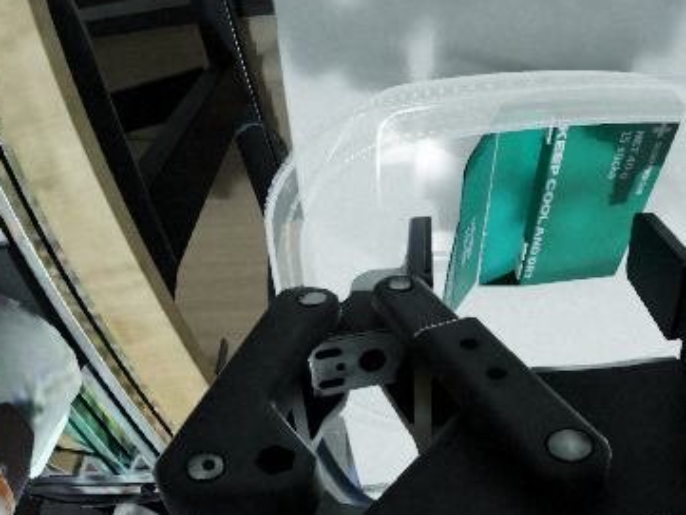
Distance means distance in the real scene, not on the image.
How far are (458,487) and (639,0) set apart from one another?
167 mm

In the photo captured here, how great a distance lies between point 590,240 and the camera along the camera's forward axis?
7.39 inches

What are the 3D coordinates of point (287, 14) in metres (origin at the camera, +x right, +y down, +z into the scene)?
(-0.019, -0.076, 0.171)

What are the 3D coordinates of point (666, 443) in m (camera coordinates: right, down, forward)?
(0.046, 0.030, 0.073)

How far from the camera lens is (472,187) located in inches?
5.73

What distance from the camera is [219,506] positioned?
0.073 meters

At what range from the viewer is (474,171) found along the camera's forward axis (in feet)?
0.462

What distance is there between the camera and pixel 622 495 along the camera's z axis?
67mm

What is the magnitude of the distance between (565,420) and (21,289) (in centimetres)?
47.8

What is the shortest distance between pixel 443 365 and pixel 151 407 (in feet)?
1.796

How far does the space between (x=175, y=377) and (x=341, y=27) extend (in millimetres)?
461

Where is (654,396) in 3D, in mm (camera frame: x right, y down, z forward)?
(50, 25, 84)

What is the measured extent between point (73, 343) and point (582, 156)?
476 mm

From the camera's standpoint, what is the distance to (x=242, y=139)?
1.046 meters

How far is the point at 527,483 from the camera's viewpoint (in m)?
0.070

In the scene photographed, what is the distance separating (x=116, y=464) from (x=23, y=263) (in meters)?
0.281

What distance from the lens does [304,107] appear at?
7.47 inches

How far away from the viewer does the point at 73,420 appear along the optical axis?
55.9 centimetres
